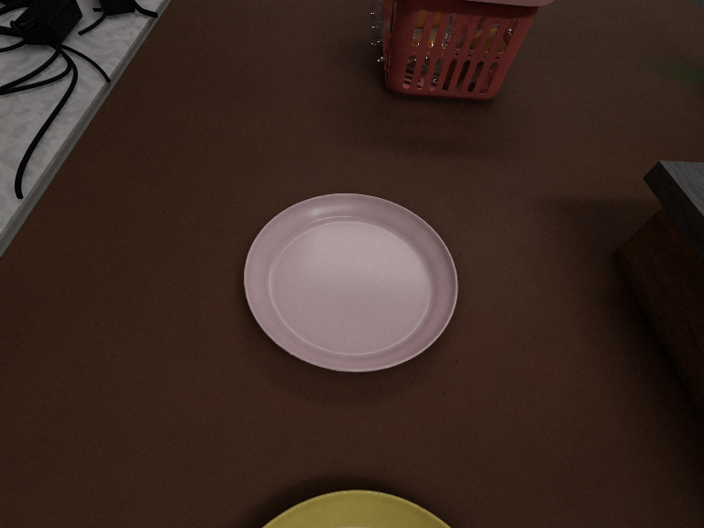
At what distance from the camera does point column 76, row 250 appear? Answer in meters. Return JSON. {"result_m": 0.346}
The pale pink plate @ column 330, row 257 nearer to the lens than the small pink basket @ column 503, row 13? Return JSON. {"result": true}
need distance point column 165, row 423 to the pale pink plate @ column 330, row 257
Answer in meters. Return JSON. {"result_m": 0.191}
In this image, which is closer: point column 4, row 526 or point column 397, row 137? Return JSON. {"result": "point column 4, row 526"}
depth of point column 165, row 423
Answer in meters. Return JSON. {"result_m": 0.265}
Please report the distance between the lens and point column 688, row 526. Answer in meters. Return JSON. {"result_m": 0.252}
